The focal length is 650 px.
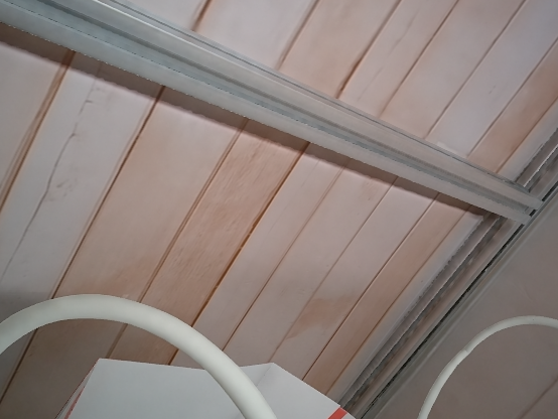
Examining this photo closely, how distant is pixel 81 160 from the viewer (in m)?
0.436

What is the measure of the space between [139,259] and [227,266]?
0.085 meters

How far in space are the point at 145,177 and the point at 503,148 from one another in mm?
367

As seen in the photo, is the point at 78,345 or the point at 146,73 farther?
the point at 78,345

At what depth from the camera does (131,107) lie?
43.0 cm

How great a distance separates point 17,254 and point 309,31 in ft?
0.846

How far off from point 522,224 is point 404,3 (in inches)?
12.26

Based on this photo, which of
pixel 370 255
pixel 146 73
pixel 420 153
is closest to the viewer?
pixel 146 73

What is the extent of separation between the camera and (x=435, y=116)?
0.579m

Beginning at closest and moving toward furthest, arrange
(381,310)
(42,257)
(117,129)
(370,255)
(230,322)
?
(117,129) < (42,257) < (230,322) < (370,255) < (381,310)

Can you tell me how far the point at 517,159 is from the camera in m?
0.669

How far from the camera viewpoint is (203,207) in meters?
0.514

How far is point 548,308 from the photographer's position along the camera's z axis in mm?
669

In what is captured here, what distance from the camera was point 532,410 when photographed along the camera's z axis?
0.665 metres

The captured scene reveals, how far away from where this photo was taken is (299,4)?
446 millimetres

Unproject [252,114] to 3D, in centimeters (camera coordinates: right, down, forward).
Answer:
(-1.7, -6.1, 41.6)

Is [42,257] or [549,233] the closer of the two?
[42,257]

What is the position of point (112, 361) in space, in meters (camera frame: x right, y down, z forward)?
(-0.057, 0.052, 0.224)

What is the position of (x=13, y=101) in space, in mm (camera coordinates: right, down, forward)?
(-159, -65, 389)

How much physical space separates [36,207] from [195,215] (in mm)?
123

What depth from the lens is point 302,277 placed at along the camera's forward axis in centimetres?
62.7

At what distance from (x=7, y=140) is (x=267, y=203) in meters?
0.217

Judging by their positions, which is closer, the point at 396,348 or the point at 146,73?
the point at 146,73
